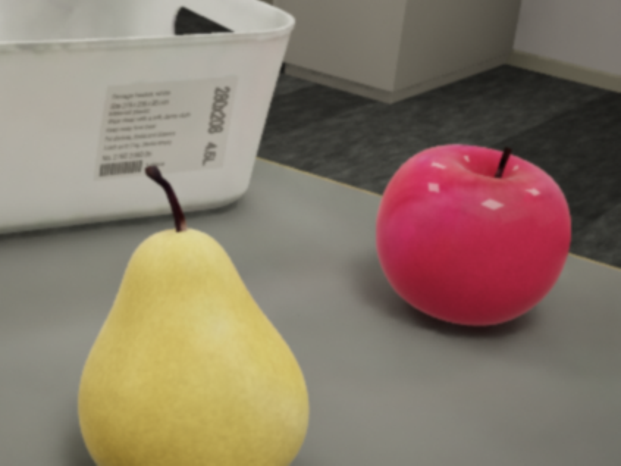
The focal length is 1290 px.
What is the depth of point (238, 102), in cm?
61.7
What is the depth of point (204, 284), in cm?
38.5
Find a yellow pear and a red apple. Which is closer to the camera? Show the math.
Yellow pear: pixel (210, 369), depth ≈ 37.7 cm
Red apple: pixel (439, 218), depth ≈ 52.2 cm
Comparison: 37.7 < 52.2
Answer: yellow pear
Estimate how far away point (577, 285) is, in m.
0.61
